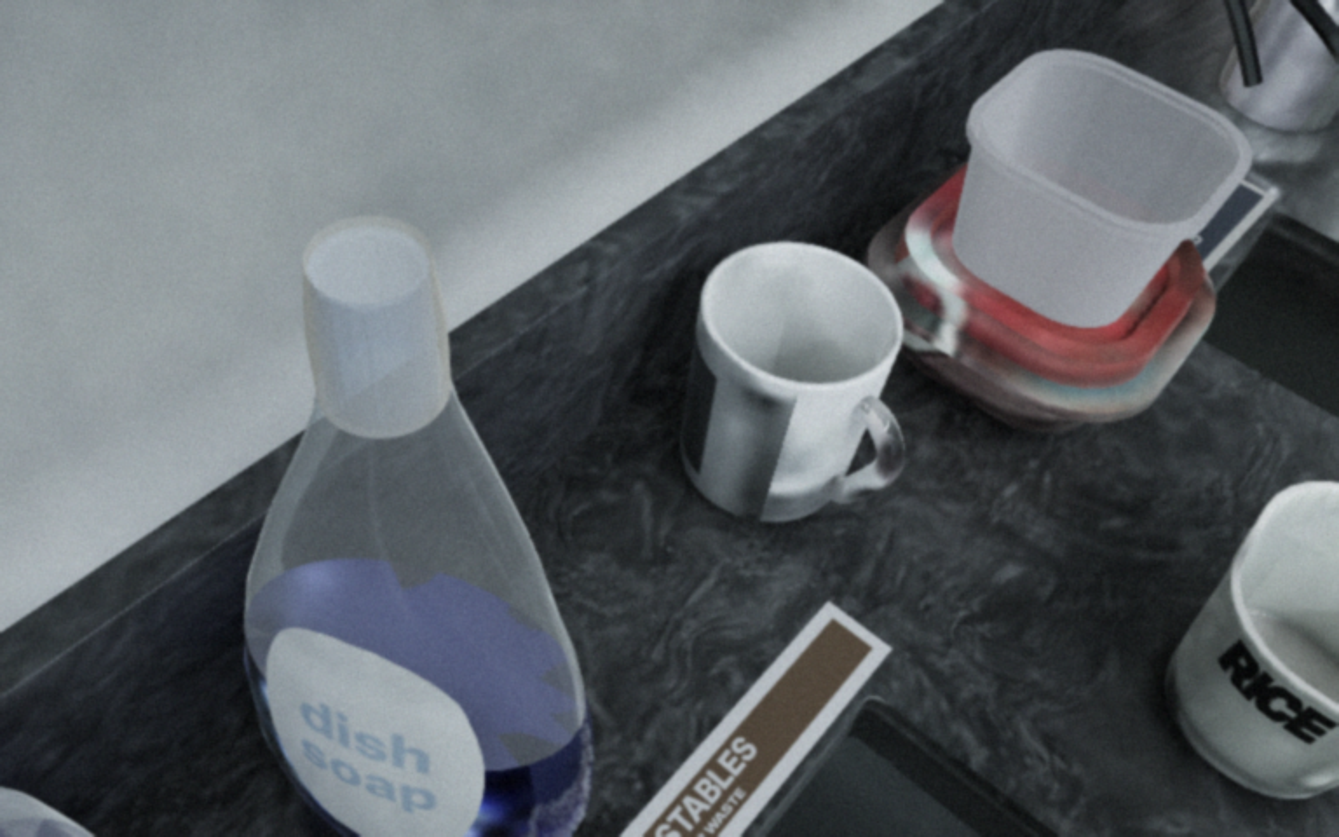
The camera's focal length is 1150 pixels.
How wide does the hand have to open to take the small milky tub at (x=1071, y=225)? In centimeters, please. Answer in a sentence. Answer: I'd put it at 10.2cm.
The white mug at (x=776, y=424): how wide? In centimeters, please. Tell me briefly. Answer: 8.2cm or so.
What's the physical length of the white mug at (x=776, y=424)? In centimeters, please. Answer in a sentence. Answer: It's about 12.0cm long.
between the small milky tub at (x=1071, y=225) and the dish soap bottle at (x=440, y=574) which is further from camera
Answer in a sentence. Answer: That would be the small milky tub.
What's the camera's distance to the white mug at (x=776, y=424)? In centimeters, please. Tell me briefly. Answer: Around 45.8cm.
